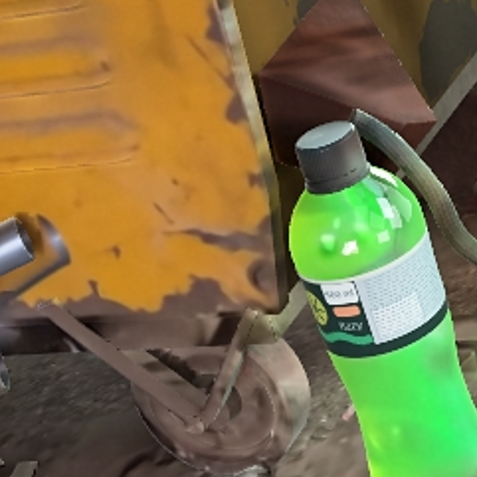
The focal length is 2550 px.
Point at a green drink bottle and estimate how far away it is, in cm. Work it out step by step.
Position in the image: (381, 341)
Opposite edges: (336, 368), (452, 329)
Size in the image = √((452 − 336)² + (368 − 329)²) = 122 px
Physical size ≈ 6.1 cm
Depth = focal length × physical size / size in the image = 2550 × 6.1 / 122 = 127.5 cm
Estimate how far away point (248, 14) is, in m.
1.26
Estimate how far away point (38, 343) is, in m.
1.42
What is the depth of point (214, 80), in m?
1.26
